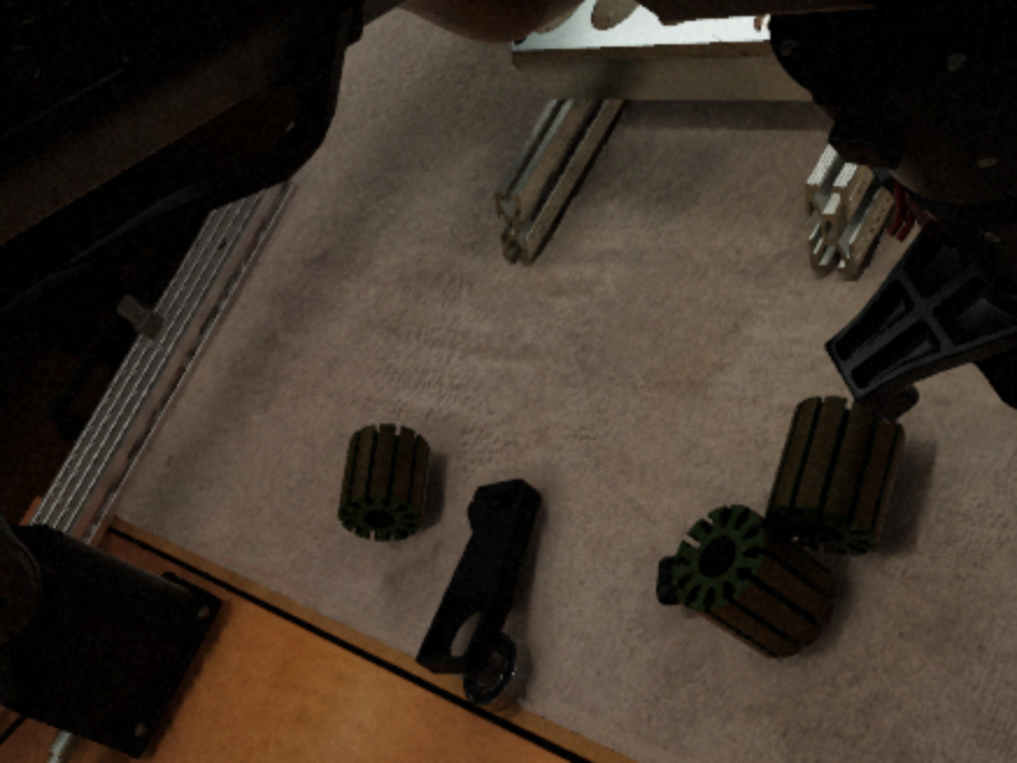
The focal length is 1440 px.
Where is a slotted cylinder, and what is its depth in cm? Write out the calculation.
Position in the image: (717, 575)
Opposite edges: (723, 630), (786, 535)
Span in the image = sqrt((786 - 723)^2 + (630 - 535)^2) = 114 px
True span: about 3.9 cm
Depth = focal length * true span / span in the image = 1440 * 3.9 / 114 = 49.3 cm
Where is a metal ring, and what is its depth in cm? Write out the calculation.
Position in the image: (513, 659)
Opposite edges: (474, 705), (528, 645)
Span in the image = sqrt((528 - 474)^2 + (705 - 645)^2) = 81 px
True span: about 3.3 cm
Depth = focal length * true span / span in the image = 1440 * 3.3 / 81 = 58.7 cm
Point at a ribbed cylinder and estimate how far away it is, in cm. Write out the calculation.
Position in the image: (845, 485)
Opposite edges: (779, 459), (891, 491)
Span in the image = sqrt((891 - 779)^2 + (491 - 459)^2) = 116 px
True span: about 3.9 cm
Depth = focal length * true span / span in the image = 1440 * 3.9 / 116 = 48.4 cm
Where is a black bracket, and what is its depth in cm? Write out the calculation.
Position in the image: (513, 501)
Opposite edges: (449, 674), (516, 479)
Span in the image = sqrt((516 - 449)^2 + (674 - 479)^2) = 206 px
True span: about 9.3 cm
Depth = focal length * true span / span in the image = 1440 * 9.3 / 206 = 65.0 cm
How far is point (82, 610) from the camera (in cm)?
74.5
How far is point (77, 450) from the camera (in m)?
1.007
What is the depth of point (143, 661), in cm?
76.8
